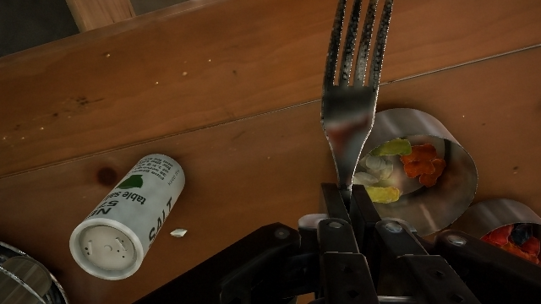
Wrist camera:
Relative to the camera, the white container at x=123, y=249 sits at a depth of 20.6 cm.
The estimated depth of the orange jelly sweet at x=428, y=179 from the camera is 27.1 cm.
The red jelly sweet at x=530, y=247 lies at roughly 28.6 cm from the camera.
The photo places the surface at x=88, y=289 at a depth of 34.6 cm.
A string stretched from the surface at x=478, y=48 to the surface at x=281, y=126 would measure 14.3 cm.
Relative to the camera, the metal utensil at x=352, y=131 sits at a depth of 15.4 cm.
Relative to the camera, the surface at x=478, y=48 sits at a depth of 24.4 cm.
